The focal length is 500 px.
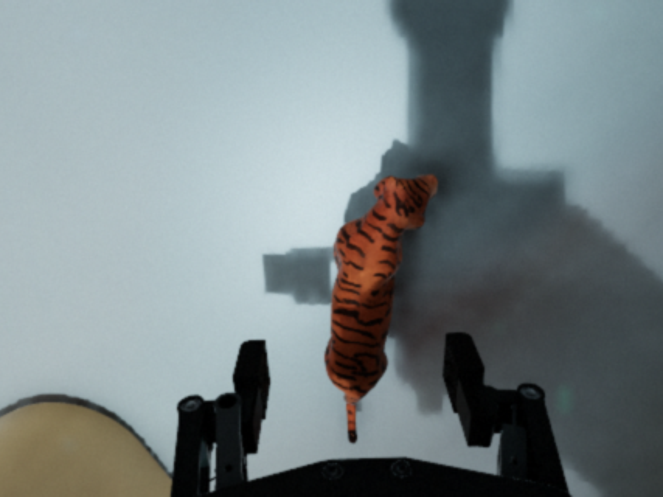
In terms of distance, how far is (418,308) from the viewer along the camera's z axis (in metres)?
0.229

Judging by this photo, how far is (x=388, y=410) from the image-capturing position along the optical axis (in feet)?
0.803

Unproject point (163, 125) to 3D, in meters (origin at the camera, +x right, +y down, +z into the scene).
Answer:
(-0.073, -0.054, 0.216)

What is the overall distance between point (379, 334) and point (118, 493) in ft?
0.500

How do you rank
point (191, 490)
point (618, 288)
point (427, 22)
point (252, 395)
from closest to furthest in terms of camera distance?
1. point (191, 490)
2. point (252, 395)
3. point (427, 22)
4. point (618, 288)

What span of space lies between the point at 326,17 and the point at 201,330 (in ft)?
0.497

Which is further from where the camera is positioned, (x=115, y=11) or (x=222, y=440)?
(x=115, y=11)

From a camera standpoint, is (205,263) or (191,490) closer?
(191,490)

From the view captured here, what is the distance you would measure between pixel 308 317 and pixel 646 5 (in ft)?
0.614

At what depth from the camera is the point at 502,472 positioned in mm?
119

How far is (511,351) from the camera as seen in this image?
0.758 feet

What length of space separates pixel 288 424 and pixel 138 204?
130 millimetres

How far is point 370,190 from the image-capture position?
216mm

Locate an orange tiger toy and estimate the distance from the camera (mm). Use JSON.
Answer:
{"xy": [371, 305], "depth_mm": 179}

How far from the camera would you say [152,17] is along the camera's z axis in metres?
0.204

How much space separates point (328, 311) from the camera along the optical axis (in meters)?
0.233

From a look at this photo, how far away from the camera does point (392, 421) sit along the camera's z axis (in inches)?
9.69

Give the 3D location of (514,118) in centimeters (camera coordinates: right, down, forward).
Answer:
(7.5, -5.3, 20.3)
